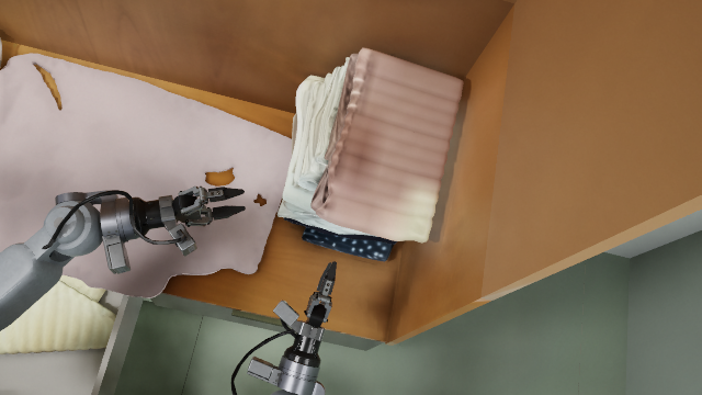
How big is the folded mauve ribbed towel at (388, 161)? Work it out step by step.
Actual size ≈ 35.4 cm
Edges: (369, 234), (415, 63)
Size in the image = sqrt((415 - 369)^2 + (234 - 63)^2) = 177 px
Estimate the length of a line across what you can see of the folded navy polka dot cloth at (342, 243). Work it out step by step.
Actual size ≈ 22.0 cm
Edges: (302, 235), (390, 253)
Size in the image = sqrt((390 - 302)^2 + (253 - 235)^2) = 90 px
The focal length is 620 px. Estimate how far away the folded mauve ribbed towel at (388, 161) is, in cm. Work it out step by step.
Distance from the camera = focal length * actual size / size in the image = 620 * 35.4 / 177 = 124.0 cm
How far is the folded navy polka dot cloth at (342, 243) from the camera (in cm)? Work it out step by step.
Distance from the camera = focal length * actual size / size in the image = 620 * 22.0 / 90 = 151.6 cm
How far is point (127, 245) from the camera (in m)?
1.460
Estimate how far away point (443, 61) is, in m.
1.327
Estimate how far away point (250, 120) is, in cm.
163.6
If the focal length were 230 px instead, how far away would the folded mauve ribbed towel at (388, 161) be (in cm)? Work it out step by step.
Distance from the camera = focal length * actual size / size in the image = 230 * 35.4 / 177 = 46.0 cm
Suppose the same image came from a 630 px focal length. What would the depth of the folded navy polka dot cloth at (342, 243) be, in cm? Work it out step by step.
Distance from the camera = focal length * actual size / size in the image = 630 * 22.0 / 90 = 154.0 cm
